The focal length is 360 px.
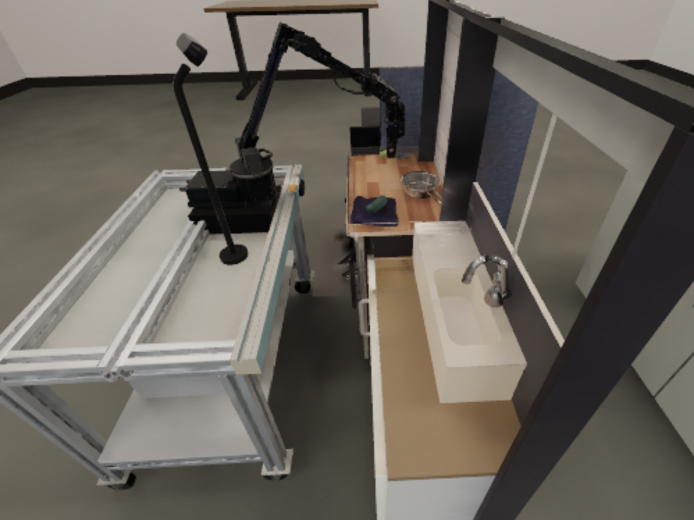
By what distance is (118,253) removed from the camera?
852 millimetres

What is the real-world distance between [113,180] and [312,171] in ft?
3.84

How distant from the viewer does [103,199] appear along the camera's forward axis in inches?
79.63

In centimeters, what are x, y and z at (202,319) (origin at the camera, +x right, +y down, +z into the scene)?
(-26.2, 10.5, 68.4)

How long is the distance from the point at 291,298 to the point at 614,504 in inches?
42.39

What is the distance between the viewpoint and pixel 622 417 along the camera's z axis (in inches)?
36.96

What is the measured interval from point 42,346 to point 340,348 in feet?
2.41

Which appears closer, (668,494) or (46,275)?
(668,494)

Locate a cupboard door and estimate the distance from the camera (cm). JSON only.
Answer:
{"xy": [383, 499], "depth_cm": 55.7}

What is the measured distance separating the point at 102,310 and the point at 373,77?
2.460 feet

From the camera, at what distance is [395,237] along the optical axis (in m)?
0.79

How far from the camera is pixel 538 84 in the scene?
40.7 cm

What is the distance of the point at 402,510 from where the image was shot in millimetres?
581

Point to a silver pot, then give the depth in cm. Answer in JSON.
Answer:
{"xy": [430, 182], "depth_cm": 91.2}

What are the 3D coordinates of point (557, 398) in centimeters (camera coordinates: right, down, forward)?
(20.0, 13.0, 33.1)

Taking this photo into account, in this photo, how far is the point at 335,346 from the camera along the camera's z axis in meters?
1.19

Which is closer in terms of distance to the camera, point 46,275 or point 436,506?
point 436,506

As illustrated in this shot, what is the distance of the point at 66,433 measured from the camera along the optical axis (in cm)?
71.7

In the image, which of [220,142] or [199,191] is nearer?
[199,191]
